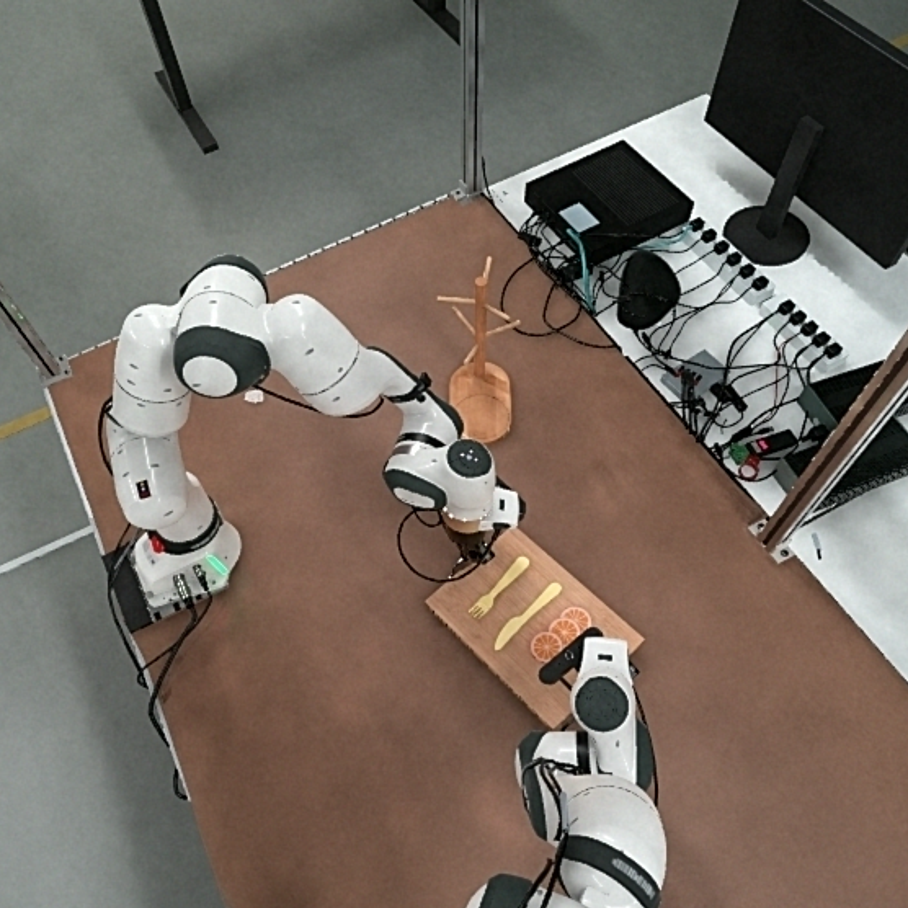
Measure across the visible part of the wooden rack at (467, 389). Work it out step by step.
Physical span ≈ 32.8 cm
Edge pixels: (475, 285), (495, 442)
Span in the image = √((495 - 475)² + (442 - 285)²) = 158 px
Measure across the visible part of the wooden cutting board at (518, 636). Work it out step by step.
Physical span ≈ 23.7 cm
Edge pixels: (488, 667), (576, 579)
Span in the image = √((576 - 488)² + (667 - 579)²) = 124 px
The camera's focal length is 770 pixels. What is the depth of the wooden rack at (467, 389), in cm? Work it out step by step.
Distance = focal length × physical span / span in the image = 770 × 32.8 / 158 = 159.8 cm
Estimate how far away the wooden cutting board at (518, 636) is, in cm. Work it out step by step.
Distance = focal length × physical span / span in the image = 770 × 23.7 / 124 = 147.2 cm
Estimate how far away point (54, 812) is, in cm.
208.7
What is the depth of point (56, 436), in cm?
268.9
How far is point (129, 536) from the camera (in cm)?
161.0
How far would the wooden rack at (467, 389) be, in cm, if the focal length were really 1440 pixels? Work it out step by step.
Distance = focal length × physical span / span in the image = 1440 × 32.8 / 158 = 298.9 cm
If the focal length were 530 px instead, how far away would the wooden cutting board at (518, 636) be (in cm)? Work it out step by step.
Distance = focal length × physical span / span in the image = 530 × 23.7 / 124 = 101.3 cm
